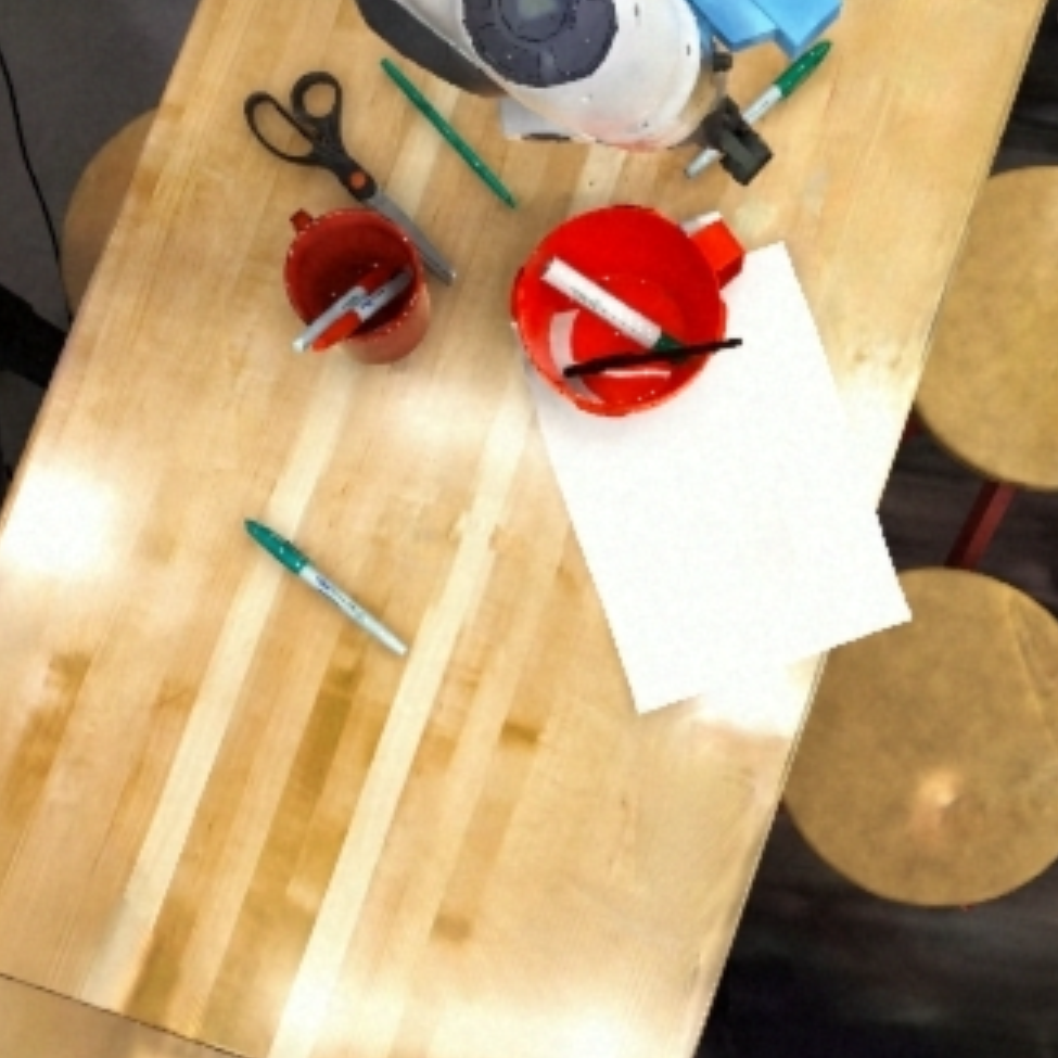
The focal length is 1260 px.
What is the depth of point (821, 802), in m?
1.220
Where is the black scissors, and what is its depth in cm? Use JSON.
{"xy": [353, 174], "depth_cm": 90.5}
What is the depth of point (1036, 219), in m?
1.268
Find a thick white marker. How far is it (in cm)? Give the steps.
Pixel: (620, 310)
Edges: (543, 264), (657, 340)
Apparent span = sqrt((657 - 543)^2 + (340 - 264)^2) = 137 px
True span ≈ 9.5 cm
Distance = focal length * true span / apparent span = 1260 * 9.5 / 137 = 87.4 cm
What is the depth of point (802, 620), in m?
0.903
